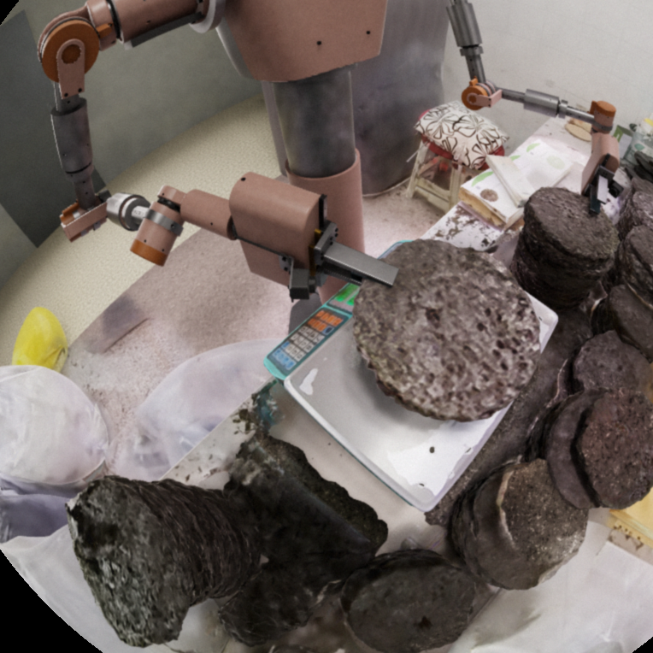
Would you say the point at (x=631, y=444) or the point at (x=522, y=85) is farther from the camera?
the point at (x=522, y=85)

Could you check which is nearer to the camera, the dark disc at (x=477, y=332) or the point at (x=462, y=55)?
the dark disc at (x=477, y=332)

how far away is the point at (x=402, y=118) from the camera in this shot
132.6 cm

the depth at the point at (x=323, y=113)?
47.5 cm

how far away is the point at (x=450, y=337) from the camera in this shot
27.8 cm

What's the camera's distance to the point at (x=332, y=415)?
35.2 cm

